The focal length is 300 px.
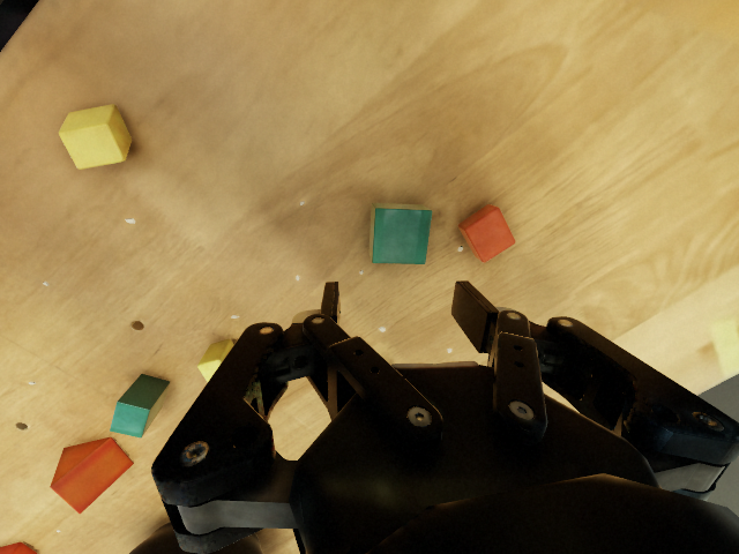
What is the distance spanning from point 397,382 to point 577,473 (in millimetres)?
43

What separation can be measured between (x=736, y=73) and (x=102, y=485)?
0.602m

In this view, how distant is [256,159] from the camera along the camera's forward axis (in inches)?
7.76

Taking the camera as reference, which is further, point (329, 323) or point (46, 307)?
point (46, 307)

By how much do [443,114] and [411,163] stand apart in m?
0.036

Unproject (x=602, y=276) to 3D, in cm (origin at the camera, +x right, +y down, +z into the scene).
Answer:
(20.5, -0.1, 26.0)

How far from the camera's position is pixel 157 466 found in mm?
60

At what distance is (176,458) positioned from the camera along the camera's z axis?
0.203 ft

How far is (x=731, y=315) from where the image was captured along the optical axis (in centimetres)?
29.3

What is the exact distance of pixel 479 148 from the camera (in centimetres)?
20.8

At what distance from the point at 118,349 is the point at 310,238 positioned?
0.186m

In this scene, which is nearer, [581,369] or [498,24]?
[581,369]

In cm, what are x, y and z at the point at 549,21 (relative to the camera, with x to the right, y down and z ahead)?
(11.1, -15.8, 18.2)

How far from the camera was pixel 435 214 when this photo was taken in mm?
223

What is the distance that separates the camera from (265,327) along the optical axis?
109mm

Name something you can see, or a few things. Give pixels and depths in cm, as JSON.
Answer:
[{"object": "green block", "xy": [404, 240], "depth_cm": 20.1}, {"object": "small yellow block", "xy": [94, 149], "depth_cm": 17.1}, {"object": "orange-red block", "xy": [486, 237], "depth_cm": 21.5}, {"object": "red triangular block", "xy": [101, 457], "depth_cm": 27.0}]

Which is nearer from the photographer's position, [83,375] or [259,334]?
[259,334]

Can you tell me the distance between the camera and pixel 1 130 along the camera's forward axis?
0.583 ft
